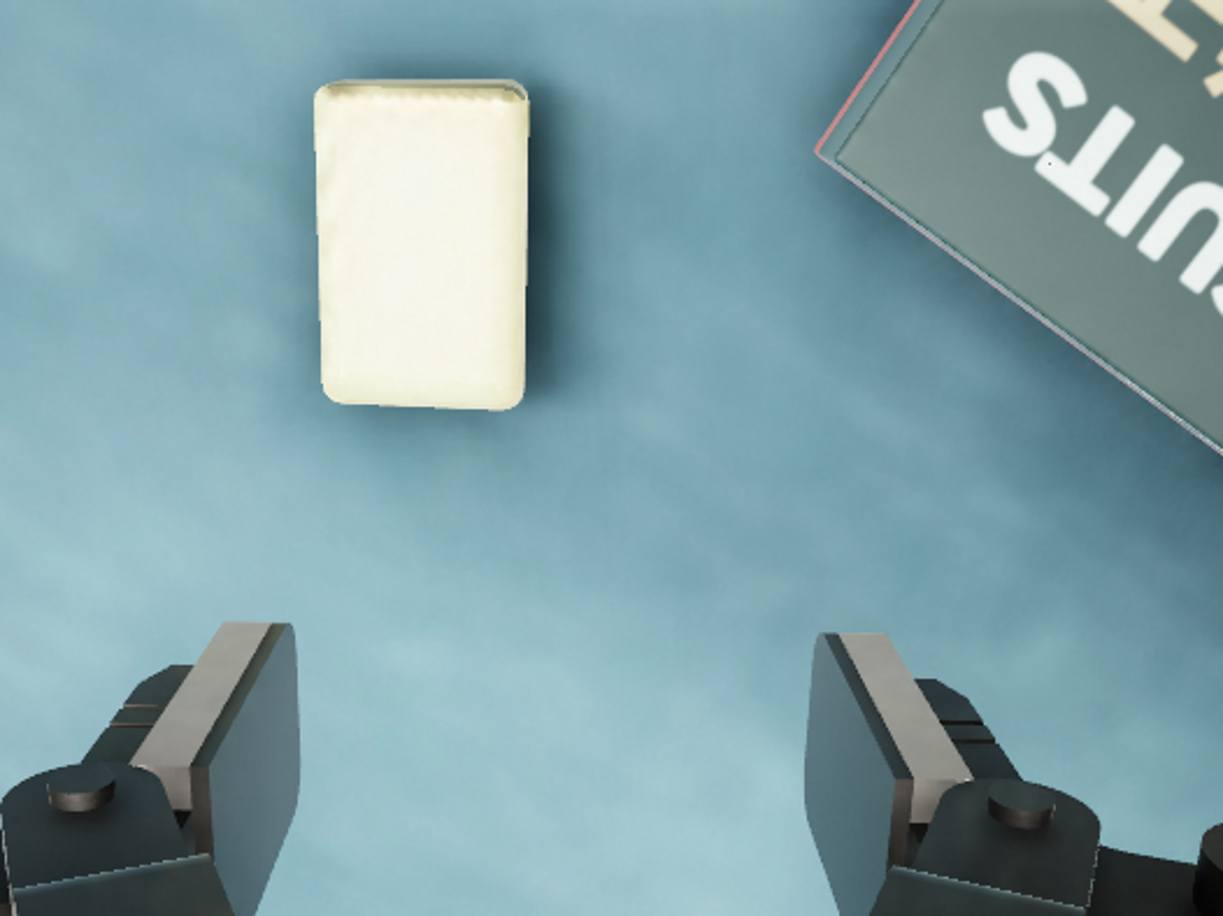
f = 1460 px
1. Quick one: is the yellow block under 1 cm wide? Answer yes or no.
no
2. Longest side of the yellow block — how long? Give it in centimeters.
approx. 4.0 cm
